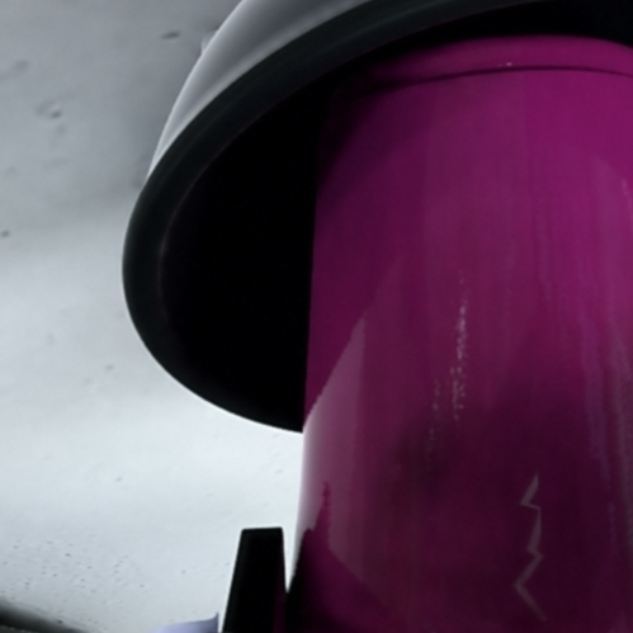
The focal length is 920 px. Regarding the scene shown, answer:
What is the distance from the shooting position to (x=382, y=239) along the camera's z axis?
13.9 cm

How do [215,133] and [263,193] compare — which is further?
[263,193]

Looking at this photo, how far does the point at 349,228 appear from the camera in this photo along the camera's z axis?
0.474 feet

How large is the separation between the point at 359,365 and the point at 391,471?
0.056ft

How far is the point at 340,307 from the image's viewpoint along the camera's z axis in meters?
0.144

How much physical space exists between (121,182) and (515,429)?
0.124 m

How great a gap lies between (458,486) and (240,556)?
3.8cm

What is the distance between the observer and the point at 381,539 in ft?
0.432

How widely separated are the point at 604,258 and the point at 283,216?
0.265ft

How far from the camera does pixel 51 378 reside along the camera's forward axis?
285 millimetres

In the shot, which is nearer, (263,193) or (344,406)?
(344,406)

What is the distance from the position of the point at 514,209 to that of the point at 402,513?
0.046 metres

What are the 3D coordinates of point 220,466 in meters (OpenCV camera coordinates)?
(-0.038, 0.058, 0.356)

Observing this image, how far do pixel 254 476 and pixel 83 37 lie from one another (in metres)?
0.223

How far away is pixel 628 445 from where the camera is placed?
127 millimetres

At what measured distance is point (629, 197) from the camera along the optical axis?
135 millimetres

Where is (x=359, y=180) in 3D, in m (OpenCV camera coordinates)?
(0.007, -0.021, 0.144)

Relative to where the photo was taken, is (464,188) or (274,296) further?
(274,296)

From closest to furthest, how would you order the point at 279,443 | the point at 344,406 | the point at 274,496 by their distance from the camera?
the point at 344,406, the point at 279,443, the point at 274,496

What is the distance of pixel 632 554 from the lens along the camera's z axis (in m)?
0.124

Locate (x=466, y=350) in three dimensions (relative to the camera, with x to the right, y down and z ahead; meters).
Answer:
(0.021, 0.005, 0.129)

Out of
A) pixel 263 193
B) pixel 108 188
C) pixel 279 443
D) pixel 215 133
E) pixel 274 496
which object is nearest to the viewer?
pixel 215 133

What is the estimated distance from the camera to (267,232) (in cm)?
19.3
